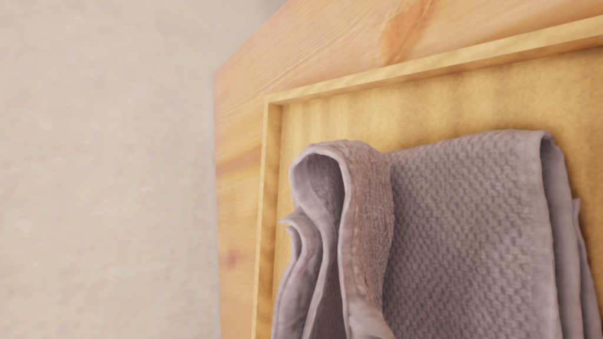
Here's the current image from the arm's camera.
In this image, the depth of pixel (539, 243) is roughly 0.166 m.
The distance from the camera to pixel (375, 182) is 0.185 m.
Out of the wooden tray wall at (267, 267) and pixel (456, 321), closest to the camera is pixel (456, 321).
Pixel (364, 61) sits 0.293 m from the camera.
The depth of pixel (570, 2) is 0.181 m.
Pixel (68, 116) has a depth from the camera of 0.463 m.
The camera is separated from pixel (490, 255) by 0.180 m.
